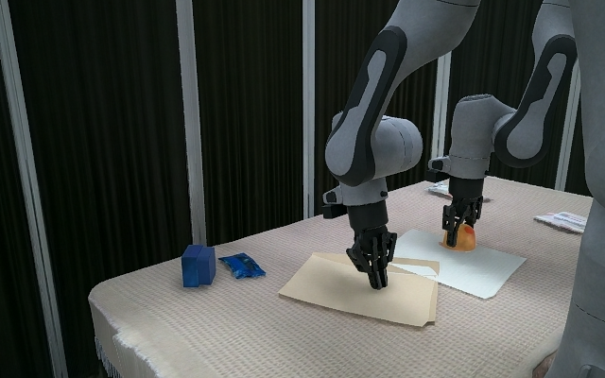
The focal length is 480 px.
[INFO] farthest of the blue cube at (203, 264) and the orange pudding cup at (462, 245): orange pudding cup
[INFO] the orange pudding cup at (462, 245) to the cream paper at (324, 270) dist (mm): 339
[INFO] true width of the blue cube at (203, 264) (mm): 71
